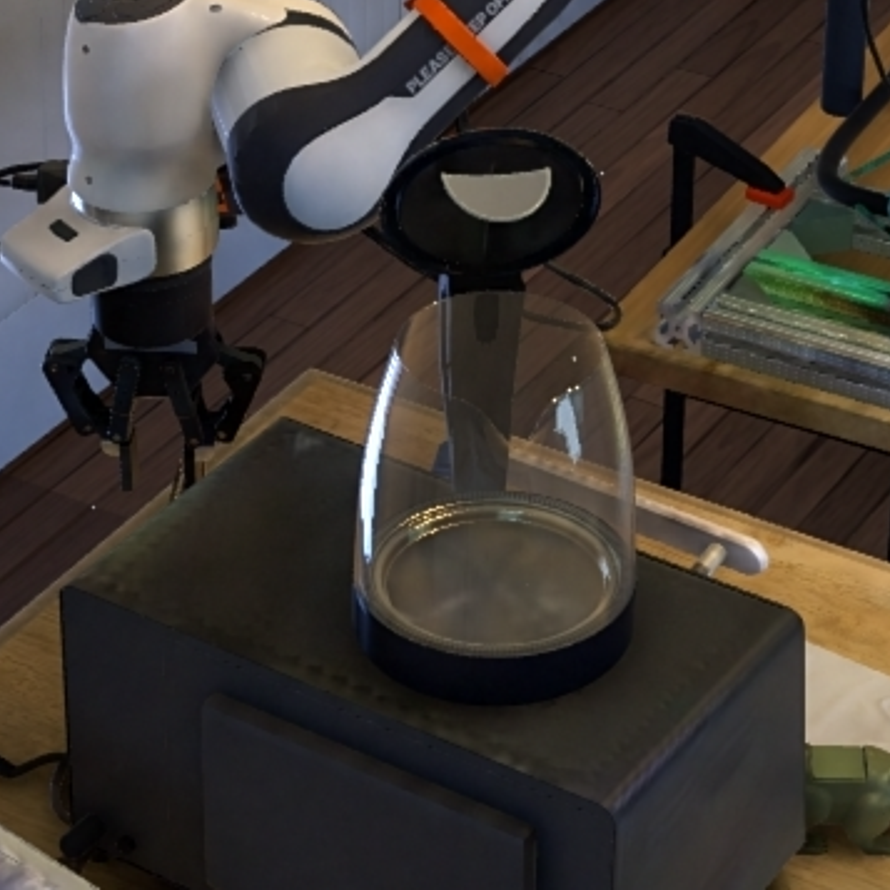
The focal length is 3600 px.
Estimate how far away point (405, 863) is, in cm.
190.8
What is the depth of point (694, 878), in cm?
195.4
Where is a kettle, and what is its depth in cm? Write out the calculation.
Position in the image: (502, 427)
Edges: (494, 127), (494, 704)
Apparent size = 704 - 127 = 577 px
True size ≈ 30.7 cm
Distance = focal length · true size / apparent size = 3600 · 30.7 / 577 = 191.5 cm
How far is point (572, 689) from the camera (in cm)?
191.0
